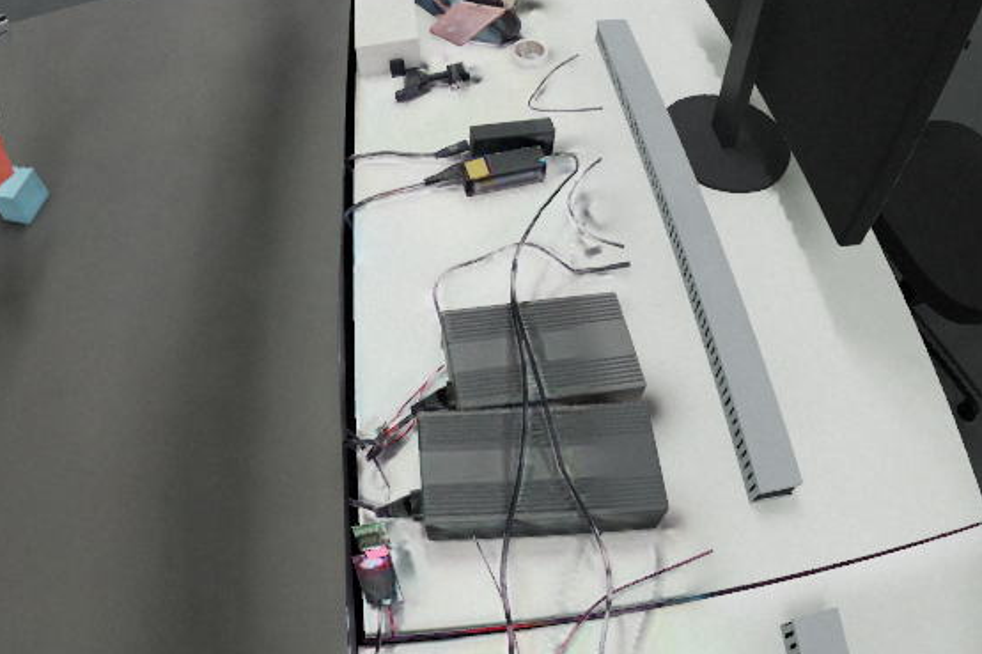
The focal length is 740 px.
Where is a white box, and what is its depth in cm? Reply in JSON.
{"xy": [376, 25], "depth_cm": 109.8}
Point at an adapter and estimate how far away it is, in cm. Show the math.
Pixel: (507, 133)
Opposite edges: (469, 138), (554, 136)
Size in pixels = sqrt((554 - 469)^2 + (138 - 136)^2) = 85 px
Physical size: about 11.4 cm
Distance = focal length * physical size / size in pixels = 740 * 11.4 / 85 = 99.2 cm
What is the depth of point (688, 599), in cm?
67.5
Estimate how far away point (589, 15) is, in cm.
120.2
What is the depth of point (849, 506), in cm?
71.4
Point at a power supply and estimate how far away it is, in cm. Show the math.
Pixel: (569, 374)
Opposite edges: (535, 365), (630, 335)
Size in pixels = sqrt((630 - 535)^2 + (365 - 335)^2) = 100 px
Physical size: about 10.8 cm
Distance = focal length * physical size / size in pixels = 740 * 10.8 / 100 = 79.9 cm
